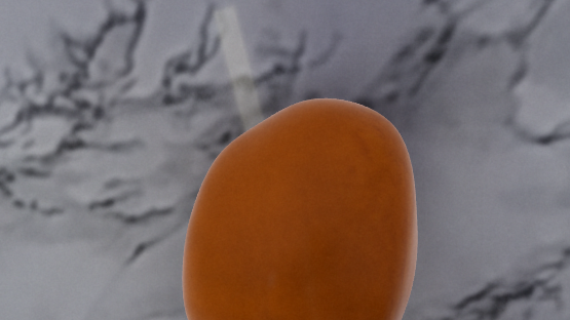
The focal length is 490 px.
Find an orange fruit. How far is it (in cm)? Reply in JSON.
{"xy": [264, 292], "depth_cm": 9.6}
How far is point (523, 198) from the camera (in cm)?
16.0
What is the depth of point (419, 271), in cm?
16.5
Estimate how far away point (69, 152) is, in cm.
17.2
